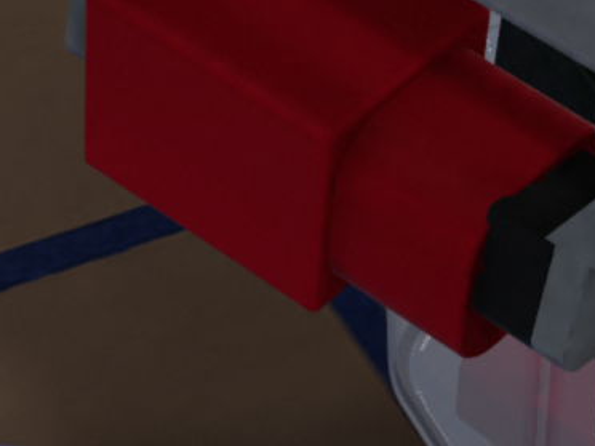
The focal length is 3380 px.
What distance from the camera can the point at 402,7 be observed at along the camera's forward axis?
0.40 m

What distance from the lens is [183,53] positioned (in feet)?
1.31

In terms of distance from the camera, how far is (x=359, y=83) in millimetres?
395

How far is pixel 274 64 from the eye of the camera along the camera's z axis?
0.40 m

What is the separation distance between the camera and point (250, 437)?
0.69 m

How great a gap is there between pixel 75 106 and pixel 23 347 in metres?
0.07

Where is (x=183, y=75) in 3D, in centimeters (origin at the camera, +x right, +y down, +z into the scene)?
(-1.4, -1.7, 40.1)

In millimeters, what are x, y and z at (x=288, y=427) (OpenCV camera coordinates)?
(-2, 42, 688)

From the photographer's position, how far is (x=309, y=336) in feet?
2.32

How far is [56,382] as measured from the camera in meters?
0.69

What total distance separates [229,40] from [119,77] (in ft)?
0.06

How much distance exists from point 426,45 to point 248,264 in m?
0.04

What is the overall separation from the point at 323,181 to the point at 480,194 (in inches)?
0.75

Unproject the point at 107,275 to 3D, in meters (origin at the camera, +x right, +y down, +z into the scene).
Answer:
(-0.040, 0.011, 0.715)

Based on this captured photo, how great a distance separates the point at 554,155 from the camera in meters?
0.39

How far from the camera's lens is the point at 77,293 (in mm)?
711
